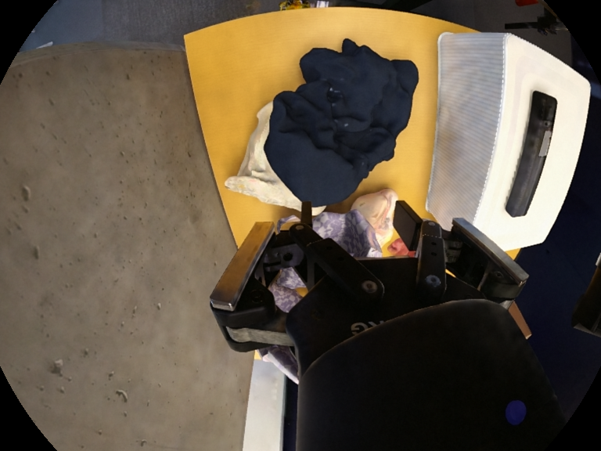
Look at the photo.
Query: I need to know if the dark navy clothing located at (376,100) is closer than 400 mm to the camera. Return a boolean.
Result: True
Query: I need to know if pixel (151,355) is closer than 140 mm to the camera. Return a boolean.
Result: False
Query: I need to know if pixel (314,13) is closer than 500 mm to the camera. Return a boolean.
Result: True
